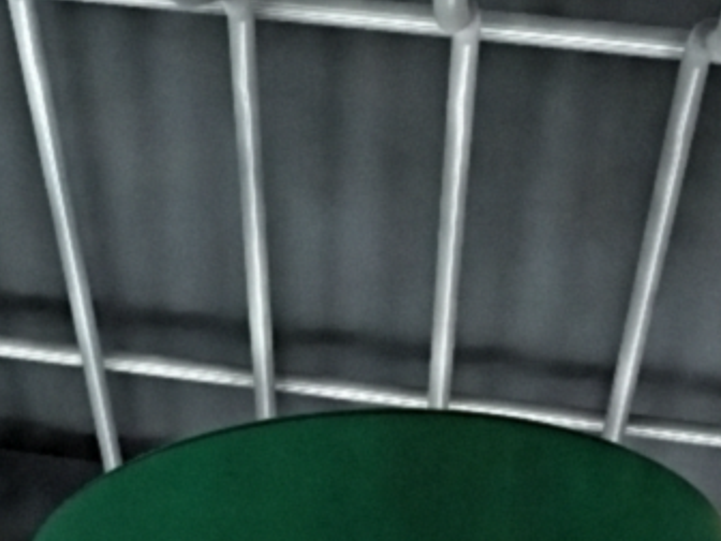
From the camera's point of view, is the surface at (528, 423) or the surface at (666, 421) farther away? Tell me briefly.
Probably the surface at (666, 421).
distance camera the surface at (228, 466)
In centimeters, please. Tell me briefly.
14.5 centimeters, roughly.
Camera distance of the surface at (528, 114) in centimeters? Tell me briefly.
That's 25.7 centimeters.
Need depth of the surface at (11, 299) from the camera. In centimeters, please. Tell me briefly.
It's roughly 30.6 centimeters from the lens.
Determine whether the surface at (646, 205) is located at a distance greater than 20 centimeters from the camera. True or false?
true
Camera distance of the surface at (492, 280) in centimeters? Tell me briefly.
Close to 28.3 centimeters.
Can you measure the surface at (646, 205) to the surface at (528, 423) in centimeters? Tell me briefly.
About 12.6 centimeters.
